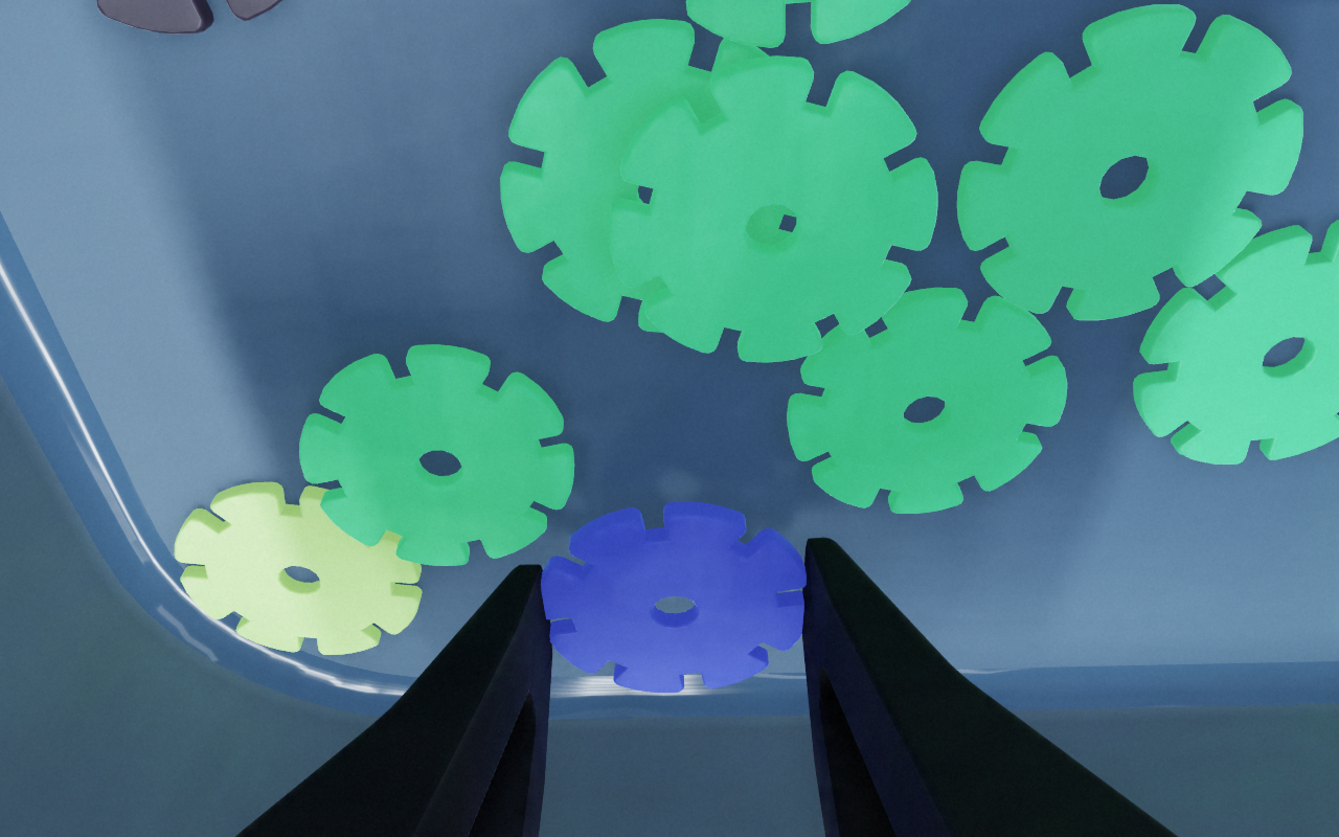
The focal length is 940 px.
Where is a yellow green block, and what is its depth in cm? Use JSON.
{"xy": [347, 589], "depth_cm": 13.0}
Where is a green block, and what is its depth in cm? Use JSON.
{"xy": [865, 443], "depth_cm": 11.5}
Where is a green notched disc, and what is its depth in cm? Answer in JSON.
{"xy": [326, 451], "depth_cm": 11.2}
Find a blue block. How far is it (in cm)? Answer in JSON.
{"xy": [612, 586], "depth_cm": 10.9}
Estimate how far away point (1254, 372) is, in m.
0.109
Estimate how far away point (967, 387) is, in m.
0.110
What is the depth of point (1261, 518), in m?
0.127
